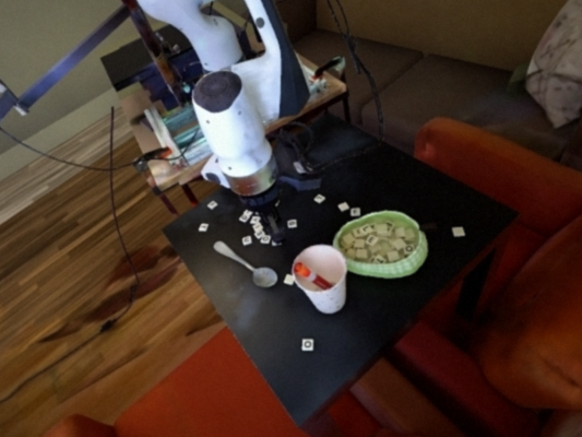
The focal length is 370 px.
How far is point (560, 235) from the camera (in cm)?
98.3
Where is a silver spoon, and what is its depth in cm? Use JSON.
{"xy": [266, 280], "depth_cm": 72.2}
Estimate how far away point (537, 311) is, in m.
0.694
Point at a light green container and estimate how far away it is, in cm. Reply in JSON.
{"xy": [394, 269], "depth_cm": 62.6}
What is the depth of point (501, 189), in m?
1.166
